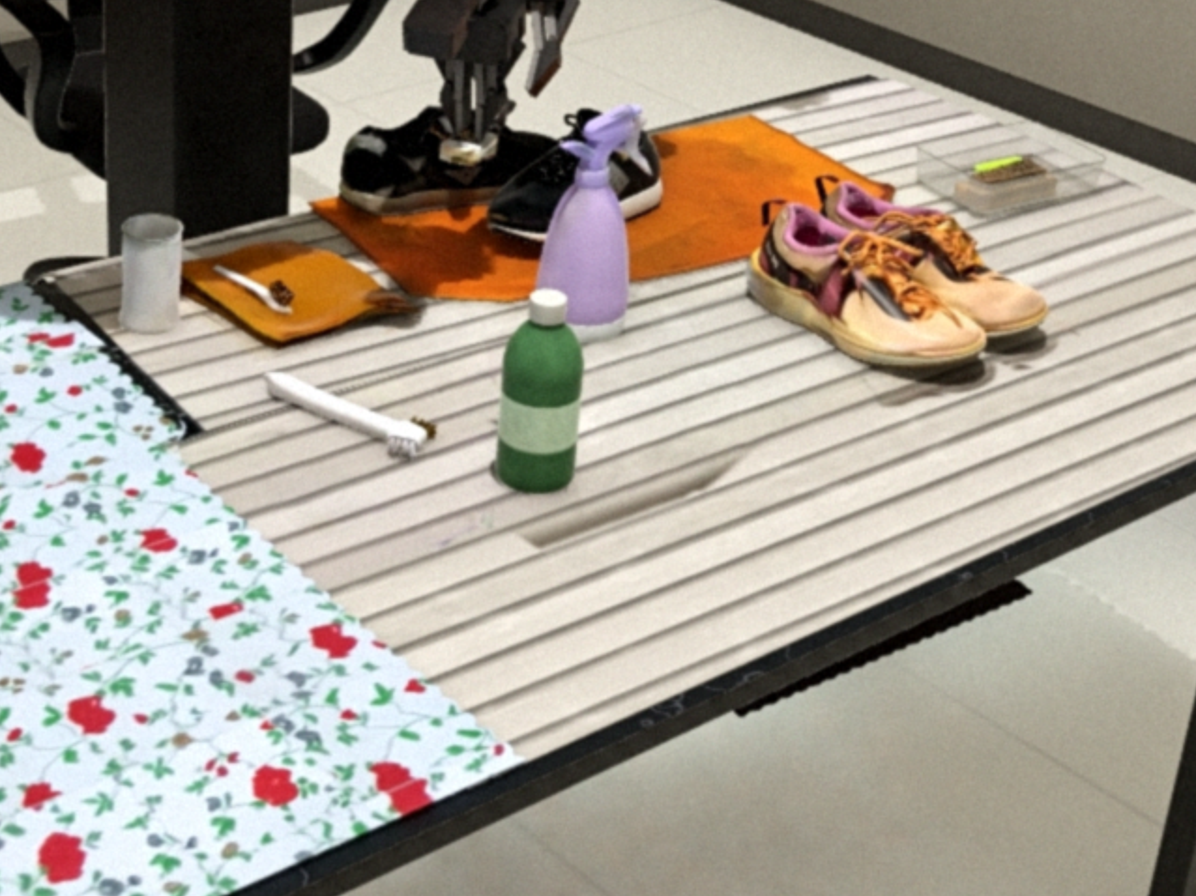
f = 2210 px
Looking at this picture, how long is the green bottle near (530, 418)? I need it in m. Return JSON.
=> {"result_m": 0.17}
Give me the width of the green bottle near (530, 418), please. I need it in m. Return JSON.
=> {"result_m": 0.06}
Which of the clear plastic tub or the white double-headed shoe brush near (281, 388) is the shorter distance from the camera? Return JSON.
=> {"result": "white double-headed shoe brush"}
